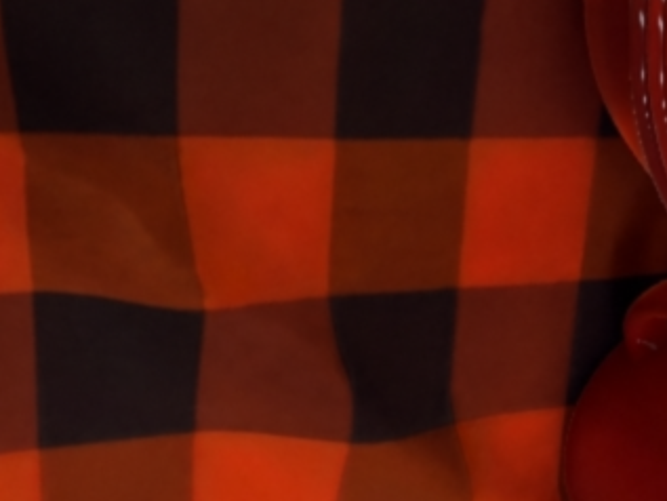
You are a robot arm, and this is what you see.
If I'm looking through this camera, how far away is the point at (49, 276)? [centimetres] 24.2 cm from the camera.
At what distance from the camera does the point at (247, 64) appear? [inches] It's about 9.9 in away.
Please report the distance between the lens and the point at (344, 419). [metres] I'd say 0.280 m.
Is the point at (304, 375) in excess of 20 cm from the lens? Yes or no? Yes.
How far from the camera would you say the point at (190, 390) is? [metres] Somewhere near 0.267 m.
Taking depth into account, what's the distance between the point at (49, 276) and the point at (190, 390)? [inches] About 1.9 in apart.
